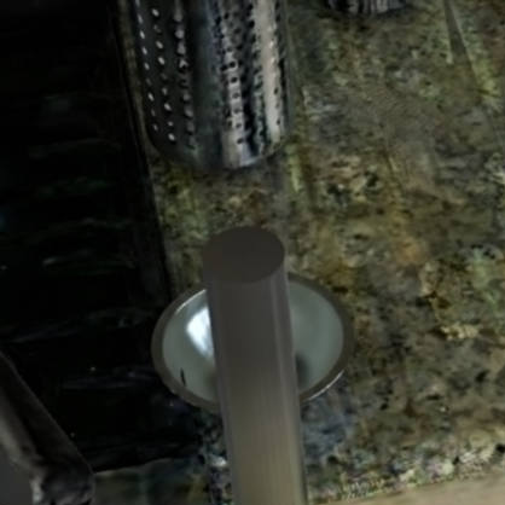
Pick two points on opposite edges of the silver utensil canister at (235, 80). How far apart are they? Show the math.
Physical size: about 11.7 cm
Edge pixels: (140, 88), (292, 76)
Apparent size = sqrt((292 - 140)^2 + (88 - 76)^2) = 152 px
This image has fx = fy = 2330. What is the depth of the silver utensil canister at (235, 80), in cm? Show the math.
Depth = focal length * physical size / apparent size = 2330 * 11.7 / 152 = 179.3 cm
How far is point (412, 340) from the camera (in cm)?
168.4
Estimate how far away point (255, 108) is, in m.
1.778
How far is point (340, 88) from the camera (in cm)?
188.3
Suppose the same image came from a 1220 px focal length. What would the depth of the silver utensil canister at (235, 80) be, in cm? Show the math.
Depth = focal length * physical size / apparent size = 1220 * 11.7 / 152 = 93.9 cm
